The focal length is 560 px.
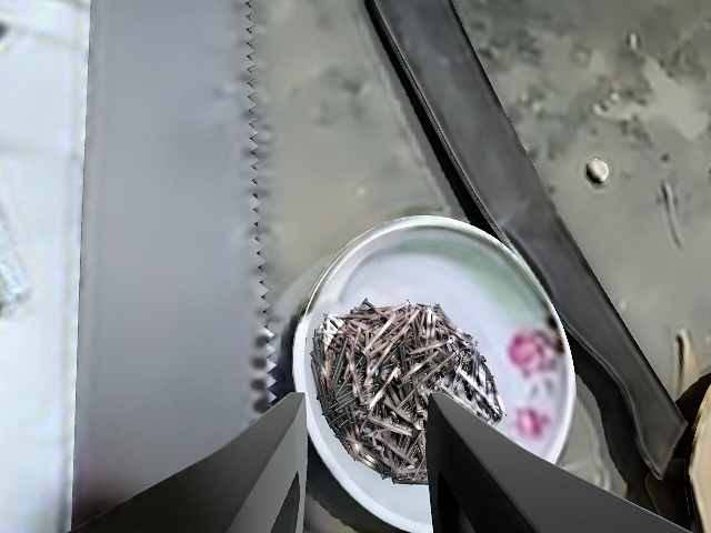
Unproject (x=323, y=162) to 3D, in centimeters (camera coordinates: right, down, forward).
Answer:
(-1.2, -3.9, 21.2)

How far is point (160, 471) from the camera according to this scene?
16.6cm

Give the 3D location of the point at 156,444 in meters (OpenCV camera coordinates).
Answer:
(-0.060, 0.053, 0.167)

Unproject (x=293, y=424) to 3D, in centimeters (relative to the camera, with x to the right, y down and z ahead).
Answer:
(-0.9, 2.4, 8.3)

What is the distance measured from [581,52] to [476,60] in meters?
0.069

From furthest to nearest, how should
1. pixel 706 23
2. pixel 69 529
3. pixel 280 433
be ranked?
1. pixel 706 23
2. pixel 69 529
3. pixel 280 433

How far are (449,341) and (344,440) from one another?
52mm

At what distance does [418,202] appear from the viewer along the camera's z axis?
0.734ft

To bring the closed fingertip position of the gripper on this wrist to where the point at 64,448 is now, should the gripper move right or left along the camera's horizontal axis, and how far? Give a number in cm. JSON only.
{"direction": "left", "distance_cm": 8.6}

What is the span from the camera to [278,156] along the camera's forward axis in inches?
8.09

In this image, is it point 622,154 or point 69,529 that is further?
point 622,154

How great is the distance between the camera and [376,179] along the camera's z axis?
0.219 metres

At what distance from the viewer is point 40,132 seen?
171 mm

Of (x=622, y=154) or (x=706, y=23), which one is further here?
(x=706, y=23)

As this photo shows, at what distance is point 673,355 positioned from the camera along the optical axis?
0.854 ft

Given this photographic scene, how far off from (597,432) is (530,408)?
0.168 feet

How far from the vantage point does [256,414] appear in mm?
181

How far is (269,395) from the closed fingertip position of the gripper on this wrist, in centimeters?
8.7

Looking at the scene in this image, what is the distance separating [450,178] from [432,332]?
67 millimetres

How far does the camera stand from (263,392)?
0.184 meters

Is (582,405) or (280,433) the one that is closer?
(280,433)

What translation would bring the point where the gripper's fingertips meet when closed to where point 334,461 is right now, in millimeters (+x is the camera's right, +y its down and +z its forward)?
(-8, 28, 60)

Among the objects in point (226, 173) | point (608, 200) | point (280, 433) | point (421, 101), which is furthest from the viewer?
point (608, 200)

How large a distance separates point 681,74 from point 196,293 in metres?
0.271

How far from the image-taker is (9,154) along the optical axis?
0.168m

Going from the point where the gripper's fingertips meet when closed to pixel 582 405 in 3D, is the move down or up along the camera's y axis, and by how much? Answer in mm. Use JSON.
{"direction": "down", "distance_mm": 30}

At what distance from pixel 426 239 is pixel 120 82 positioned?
0.114 metres
